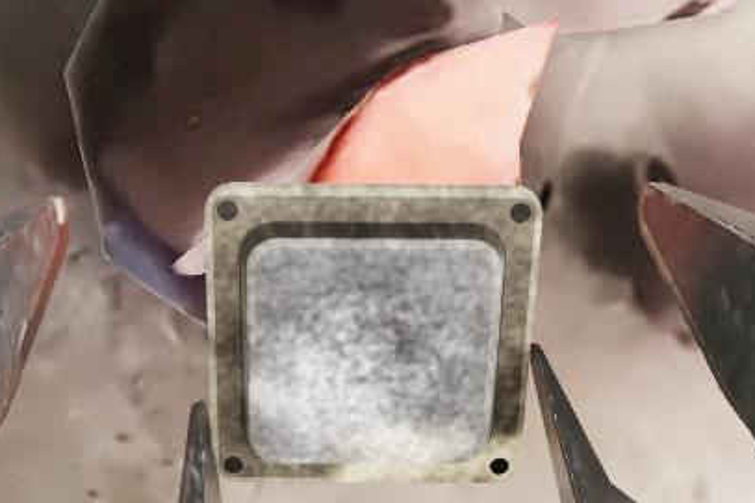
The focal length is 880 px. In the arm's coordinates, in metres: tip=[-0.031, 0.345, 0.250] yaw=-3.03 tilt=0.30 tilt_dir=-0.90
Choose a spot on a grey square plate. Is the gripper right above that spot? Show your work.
Grey square plate: at (357, 370)
Where the gripper would land: (411, 116)
Offset right in the picture ~ -0.002 m
Offset up in the picture ~ -0.040 m
Picture right, in the arm's axes = (cos(yaw), sin(yaw)) = (cos(-3.03), sin(-3.03)) = (-0.994, -0.111)
Picture up, in the arm's axes = (-sin(yaw), cos(yaw)) = (0.111, -0.994)
Move = offset right * picture right + offset up * picture up = -0.002 * (-0.994, -0.111) + (-0.040) * (0.111, -0.994) = (-0.002, 0.040) m
Goal = tip + move = (-0.031, 0.345) + (-0.002, 0.040) = (-0.033, 0.385) m
Distance to move = sqrt((-0.002)**2 + 0.040**2) = 0.040 m
Lined up (within 0.02 m)? 0.040 >= 0.02, so no
